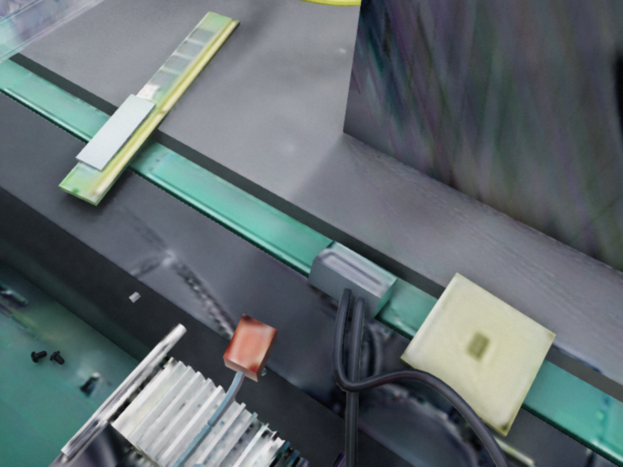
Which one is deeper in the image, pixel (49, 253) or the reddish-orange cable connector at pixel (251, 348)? Pixel (49, 253)
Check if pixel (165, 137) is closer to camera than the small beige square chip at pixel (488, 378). No
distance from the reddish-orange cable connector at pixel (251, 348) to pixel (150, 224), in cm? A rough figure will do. Approximately 9 cm
